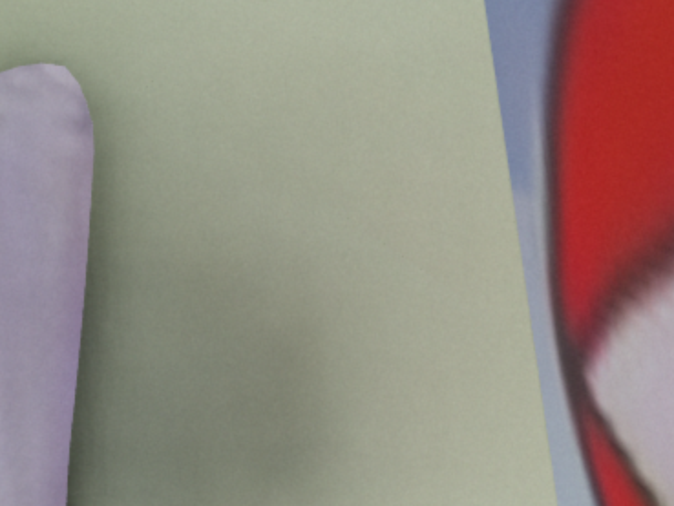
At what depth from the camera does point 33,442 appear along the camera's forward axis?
6.08 inches

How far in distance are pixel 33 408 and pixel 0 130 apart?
4.4 centimetres

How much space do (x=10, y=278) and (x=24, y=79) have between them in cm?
3.1

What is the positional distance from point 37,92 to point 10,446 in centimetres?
5.5

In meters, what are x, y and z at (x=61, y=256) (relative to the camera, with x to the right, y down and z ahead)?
(-0.043, 0.001, 0.152)

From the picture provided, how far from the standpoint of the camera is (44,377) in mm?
154

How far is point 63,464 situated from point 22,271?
3.1cm

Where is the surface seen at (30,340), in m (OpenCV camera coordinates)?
(-0.047, 0.014, 0.152)

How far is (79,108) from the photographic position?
0.494 feet

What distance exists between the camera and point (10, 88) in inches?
5.80

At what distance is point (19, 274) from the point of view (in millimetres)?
151

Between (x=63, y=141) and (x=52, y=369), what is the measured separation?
0.117ft

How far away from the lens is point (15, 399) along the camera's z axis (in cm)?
15.3

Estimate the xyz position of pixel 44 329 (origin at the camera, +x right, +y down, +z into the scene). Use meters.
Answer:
(-0.045, 0.012, 0.153)

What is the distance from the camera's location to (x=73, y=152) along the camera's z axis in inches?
5.94

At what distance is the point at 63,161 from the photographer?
0.494 ft

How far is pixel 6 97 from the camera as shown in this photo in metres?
0.147
